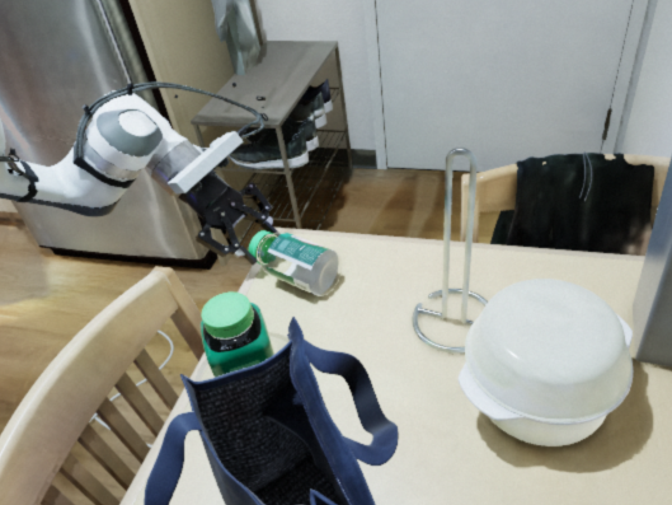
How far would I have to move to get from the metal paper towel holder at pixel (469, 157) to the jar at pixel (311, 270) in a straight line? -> 13.4 inches.
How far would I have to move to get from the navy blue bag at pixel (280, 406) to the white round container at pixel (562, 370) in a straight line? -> 12.4 inches.
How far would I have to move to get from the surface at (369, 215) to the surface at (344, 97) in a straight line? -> 21.5 inches.
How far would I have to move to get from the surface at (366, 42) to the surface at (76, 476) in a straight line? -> 78.7 inches.
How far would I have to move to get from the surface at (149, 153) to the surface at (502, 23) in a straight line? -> 67.3 inches.
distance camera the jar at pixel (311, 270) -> 35.8 inches.
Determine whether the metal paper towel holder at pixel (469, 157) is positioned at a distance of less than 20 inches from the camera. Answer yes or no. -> No.
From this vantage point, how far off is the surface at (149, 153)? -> 34.9 inches.
